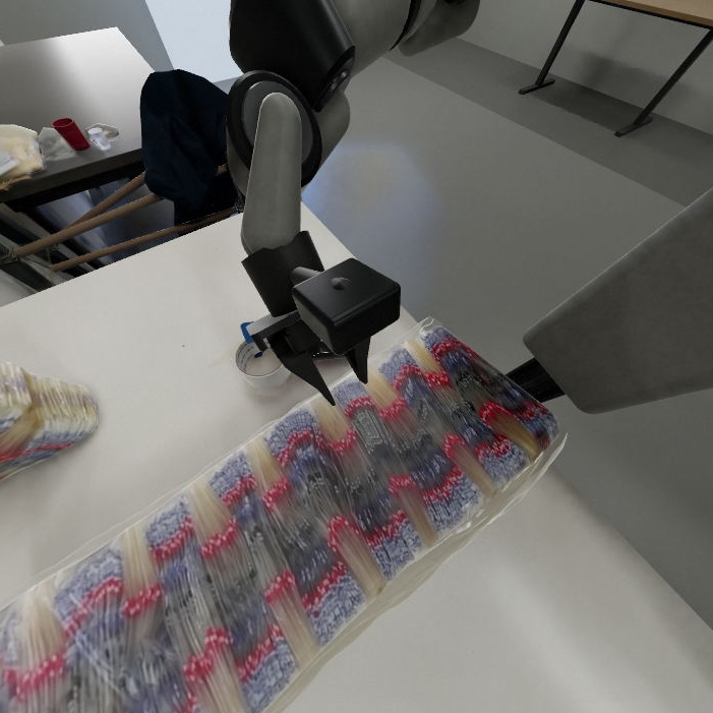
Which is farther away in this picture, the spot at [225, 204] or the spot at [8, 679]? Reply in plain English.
It would be the spot at [225, 204].
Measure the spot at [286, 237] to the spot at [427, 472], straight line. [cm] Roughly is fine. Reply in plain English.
I'd say 27 cm.
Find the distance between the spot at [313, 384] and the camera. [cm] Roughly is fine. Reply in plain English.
Depth: 19 cm.
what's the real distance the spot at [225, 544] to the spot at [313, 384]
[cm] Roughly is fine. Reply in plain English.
About 20 cm.
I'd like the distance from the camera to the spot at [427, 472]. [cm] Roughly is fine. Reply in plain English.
I'd say 26 cm.
